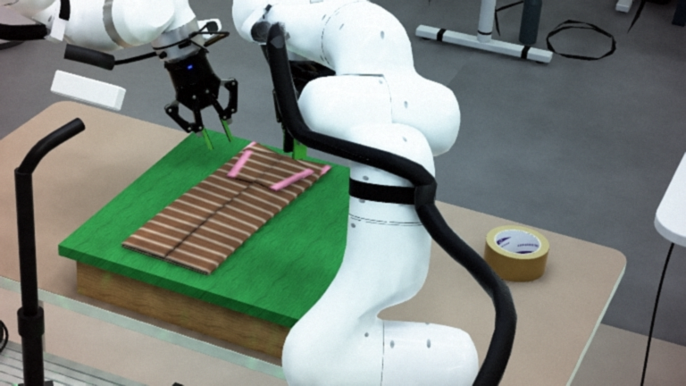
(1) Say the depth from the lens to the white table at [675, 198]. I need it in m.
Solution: roughly 2.82 meters
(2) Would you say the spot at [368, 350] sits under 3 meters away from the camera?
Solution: yep
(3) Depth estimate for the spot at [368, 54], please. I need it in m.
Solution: roughly 1.88 meters
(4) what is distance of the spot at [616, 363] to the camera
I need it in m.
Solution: roughly 3.78 meters
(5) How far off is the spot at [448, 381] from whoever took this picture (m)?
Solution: roughly 1.82 meters
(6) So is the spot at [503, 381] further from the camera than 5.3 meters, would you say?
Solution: nope
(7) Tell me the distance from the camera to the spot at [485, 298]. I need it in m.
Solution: roughly 2.39 meters
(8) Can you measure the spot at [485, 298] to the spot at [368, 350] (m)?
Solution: roughly 0.61 meters
